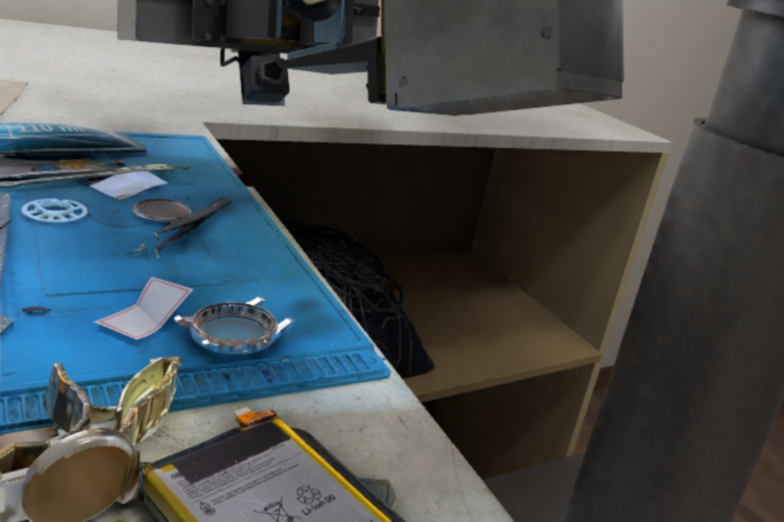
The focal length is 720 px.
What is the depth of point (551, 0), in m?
0.236
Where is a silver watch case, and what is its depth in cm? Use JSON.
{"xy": [237, 339], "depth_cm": 37.5}
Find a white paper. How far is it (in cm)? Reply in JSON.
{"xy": [118, 185], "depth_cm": 53.3}
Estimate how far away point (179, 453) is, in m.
0.279
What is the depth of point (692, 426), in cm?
65.3
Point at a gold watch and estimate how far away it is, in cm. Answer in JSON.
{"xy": [40, 482], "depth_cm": 23.7}
